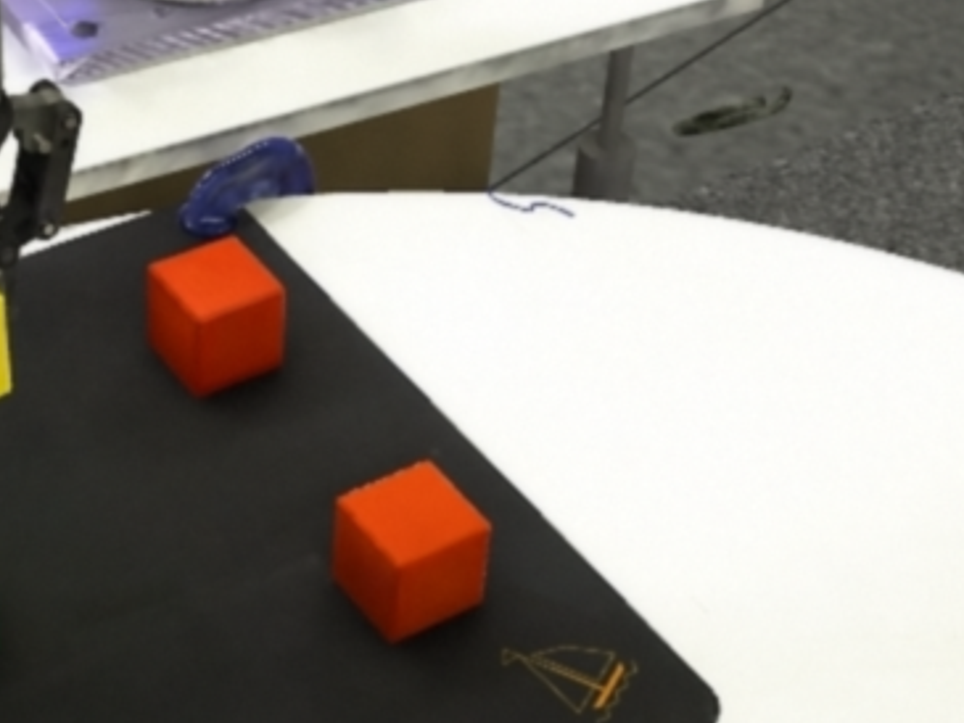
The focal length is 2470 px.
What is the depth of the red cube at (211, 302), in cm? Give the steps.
Actual size ≈ 6.8 cm
Opposite edges: (192, 249), (240, 381)
Size in the image = sqrt((240 - 192)^2 + (381 - 249)^2) = 140 px
Depth = focal length * actual size / size in the image = 2470 * 6.8 / 140 = 120.0 cm
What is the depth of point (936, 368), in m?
1.246
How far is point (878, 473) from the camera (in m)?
1.182
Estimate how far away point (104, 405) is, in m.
1.190
